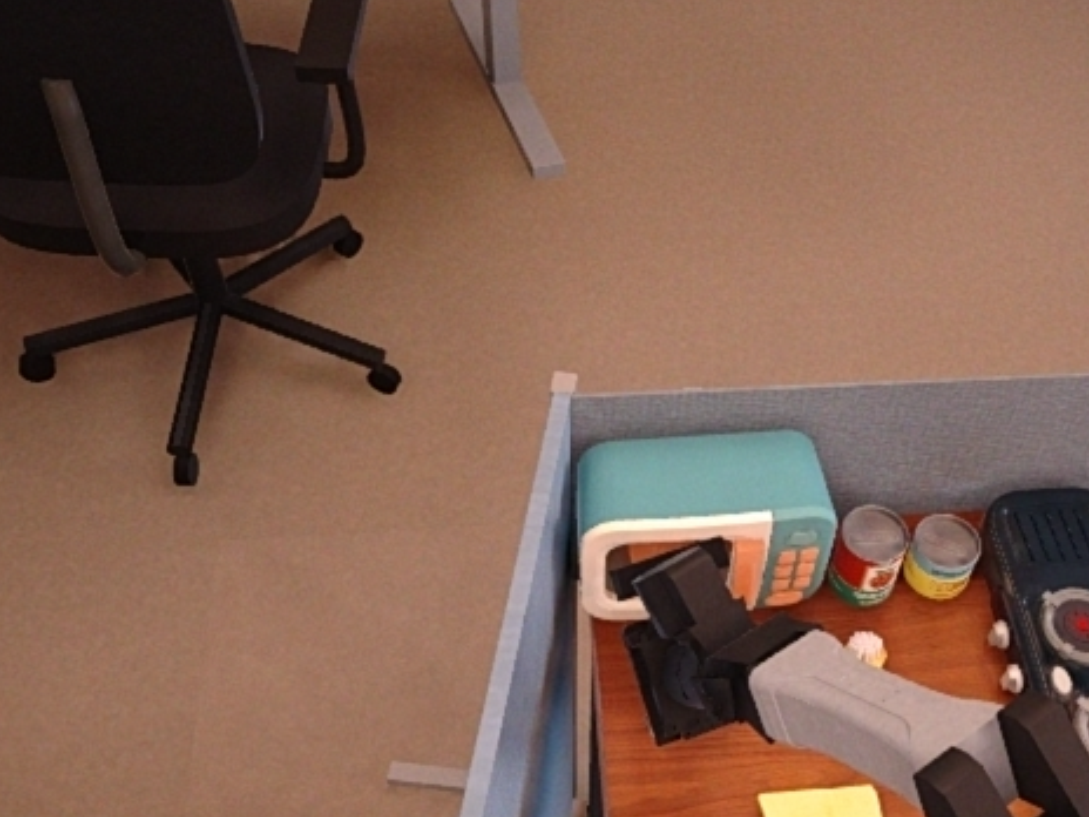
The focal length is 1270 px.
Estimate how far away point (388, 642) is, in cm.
197.7
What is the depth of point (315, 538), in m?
2.078
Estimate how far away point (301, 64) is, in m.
1.720
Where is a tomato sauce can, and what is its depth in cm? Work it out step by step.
Pixel: (855, 571)
Edge pixels: (831, 566), (894, 582)
Apparent size = sqrt((894 - 831)^2 + (582 - 566)^2) = 65 px
Real size: about 6.3 cm
Distance from the camera = focal length * real size / apparent size = 1270 * 6.3 / 65 = 123.1 cm
